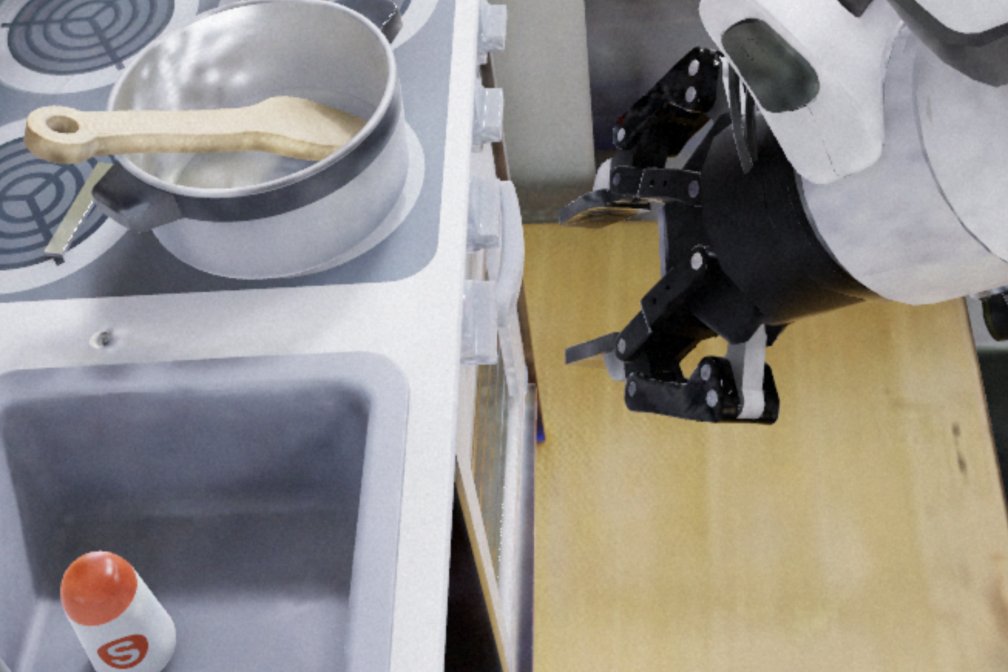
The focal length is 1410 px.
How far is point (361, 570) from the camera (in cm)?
49.4
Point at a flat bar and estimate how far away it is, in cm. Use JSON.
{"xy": [82, 204], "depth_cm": 64.4}
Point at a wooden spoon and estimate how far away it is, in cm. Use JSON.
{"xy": [223, 132], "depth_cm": 59.3}
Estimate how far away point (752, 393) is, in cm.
49.3
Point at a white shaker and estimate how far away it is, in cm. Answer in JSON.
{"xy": [135, 641], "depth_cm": 53.9}
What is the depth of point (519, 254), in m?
0.750
